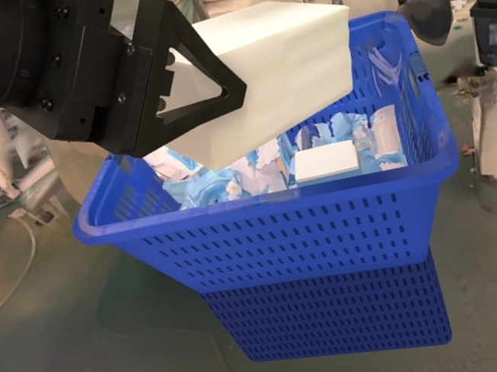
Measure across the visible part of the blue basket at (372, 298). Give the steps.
Real size ~ 56.1 cm
Edges: (231, 336), (441, 293)
Size in pixels = sqrt((441 - 231)**2 + (336 - 293)**2) = 214 px
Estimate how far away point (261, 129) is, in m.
0.264
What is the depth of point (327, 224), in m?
0.748
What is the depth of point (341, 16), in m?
0.294
